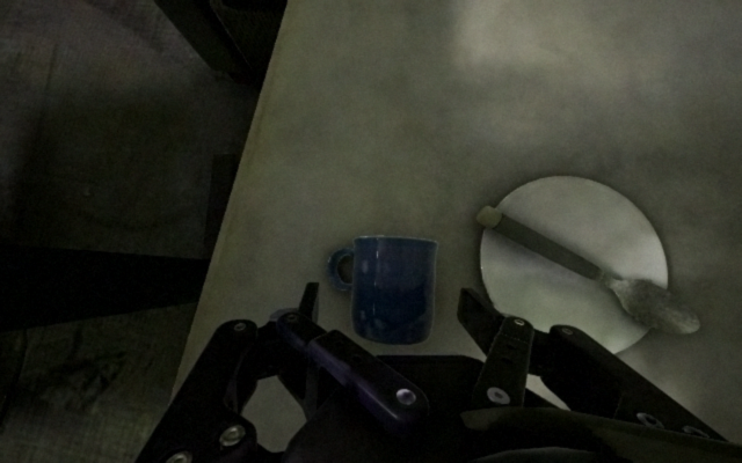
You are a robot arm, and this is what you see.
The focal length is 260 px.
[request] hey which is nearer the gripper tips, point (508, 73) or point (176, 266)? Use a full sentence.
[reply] Checking point (508, 73) against point (176, 266), the one nearer my gripper is point (508, 73).
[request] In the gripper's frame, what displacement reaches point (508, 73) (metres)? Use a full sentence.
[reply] The TCP reaches point (508, 73) after a tool-frame translation of 0.130 m right, 0.168 m up and 0.102 m forward.
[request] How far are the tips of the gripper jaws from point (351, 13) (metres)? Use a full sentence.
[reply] The distance separating point (351, 13) from the fingertips is 0.279 m.
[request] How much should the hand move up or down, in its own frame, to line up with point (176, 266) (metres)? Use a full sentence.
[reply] In gripper coordinates, the vertical correction needed to align with point (176, 266) is 0.084 m down.
